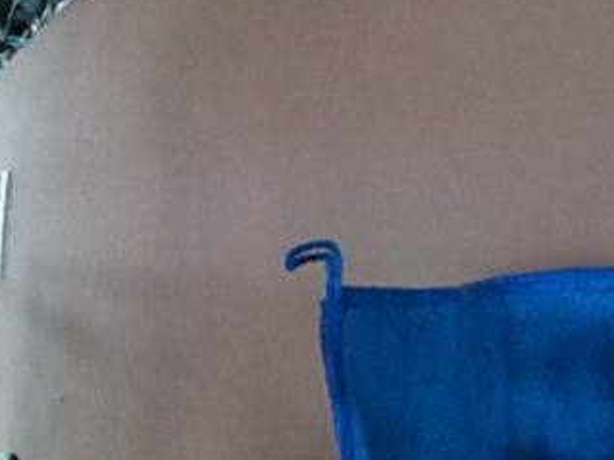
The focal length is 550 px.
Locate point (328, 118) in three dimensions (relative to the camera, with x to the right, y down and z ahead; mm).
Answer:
(14, -79, 382)

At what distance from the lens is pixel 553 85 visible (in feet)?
0.858

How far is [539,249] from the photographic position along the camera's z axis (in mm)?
262

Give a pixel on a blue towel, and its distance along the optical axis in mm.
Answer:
(528, 441), 250 mm

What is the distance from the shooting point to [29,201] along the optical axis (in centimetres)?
95.7

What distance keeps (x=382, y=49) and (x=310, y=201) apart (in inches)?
4.59

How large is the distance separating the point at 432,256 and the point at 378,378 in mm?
155

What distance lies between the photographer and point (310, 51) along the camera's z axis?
40.3 centimetres

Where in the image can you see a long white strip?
(0, 243)

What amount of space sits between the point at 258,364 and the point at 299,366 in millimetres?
47

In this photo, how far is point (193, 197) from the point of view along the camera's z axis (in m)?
0.504

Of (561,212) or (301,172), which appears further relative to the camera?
(301,172)

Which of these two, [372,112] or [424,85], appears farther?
[372,112]

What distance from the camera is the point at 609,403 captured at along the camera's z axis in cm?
22.1

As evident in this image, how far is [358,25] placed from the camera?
369 mm

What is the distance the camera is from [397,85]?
339 mm

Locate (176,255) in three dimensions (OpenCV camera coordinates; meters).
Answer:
(-0.127, 0.023, 0.520)

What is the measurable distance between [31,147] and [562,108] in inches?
39.31

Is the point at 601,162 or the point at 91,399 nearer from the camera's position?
the point at 601,162
